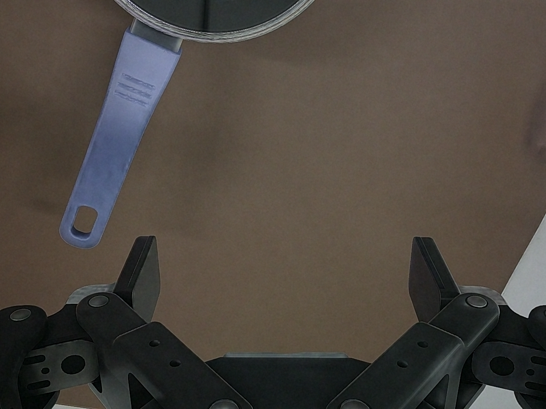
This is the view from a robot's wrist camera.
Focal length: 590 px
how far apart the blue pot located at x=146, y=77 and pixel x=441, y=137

10.4 in

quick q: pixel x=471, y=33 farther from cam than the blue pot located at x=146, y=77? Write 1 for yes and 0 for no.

1

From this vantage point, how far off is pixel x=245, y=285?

23.0 in

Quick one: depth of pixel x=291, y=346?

24.6 in

